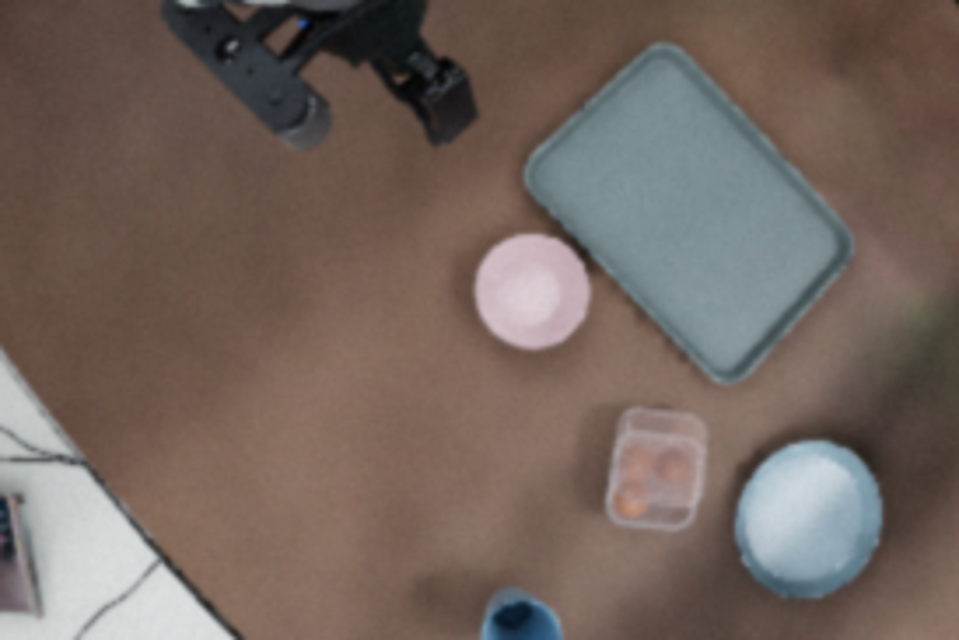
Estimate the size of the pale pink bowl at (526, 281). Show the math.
Real span ≈ 12.1 cm
Edge pixels: (532, 235), (532, 348)
Span in pixels = 348 - 235 = 113 px
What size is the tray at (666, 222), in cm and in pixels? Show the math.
Real span ≈ 34.5 cm
Edge pixels: (588, 103), (797, 318)
Span in pixels = √((797 - 588)² + (318 - 103)²) = 300 px
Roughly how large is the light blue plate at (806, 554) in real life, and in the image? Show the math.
Real span ≈ 18.7 cm
Edge pixels: (752, 575), (864, 463)
Span in pixels = √((864 - 752)² + (575 - 463)²) = 158 px
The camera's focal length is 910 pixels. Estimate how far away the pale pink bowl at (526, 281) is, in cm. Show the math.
Distance from the camera = focal length × real span / span in pixels = 910 × 12.1 / 113 = 97.4 cm
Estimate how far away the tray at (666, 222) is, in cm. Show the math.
Distance from the camera = focal length × real span / span in pixels = 910 × 34.5 / 300 = 104.7 cm
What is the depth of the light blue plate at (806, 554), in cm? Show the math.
Distance from the camera = focal length × real span / span in pixels = 910 × 18.7 / 158 = 107.7 cm
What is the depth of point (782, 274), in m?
1.048
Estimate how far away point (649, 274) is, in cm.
101.5
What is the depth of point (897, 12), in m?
1.109
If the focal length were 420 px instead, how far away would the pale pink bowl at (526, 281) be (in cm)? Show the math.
Distance from the camera = focal length × real span / span in pixels = 420 × 12.1 / 113 = 45.0 cm
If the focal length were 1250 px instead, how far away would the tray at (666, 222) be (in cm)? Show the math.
Distance from the camera = focal length × real span / span in pixels = 1250 × 34.5 / 300 = 143.8 cm
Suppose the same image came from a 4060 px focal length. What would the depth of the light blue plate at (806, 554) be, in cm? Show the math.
Distance from the camera = focal length × real span / span in pixels = 4060 × 18.7 / 158 = 480.5 cm
